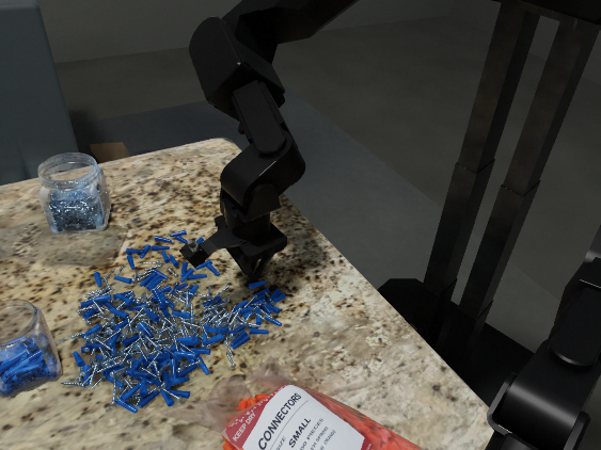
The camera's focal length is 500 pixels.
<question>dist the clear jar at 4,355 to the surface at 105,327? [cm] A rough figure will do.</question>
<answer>14 centimeters</answer>
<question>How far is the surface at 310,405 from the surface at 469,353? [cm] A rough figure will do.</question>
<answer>68 centimeters</answer>
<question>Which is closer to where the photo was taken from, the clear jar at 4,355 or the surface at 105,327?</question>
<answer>the clear jar at 4,355</answer>
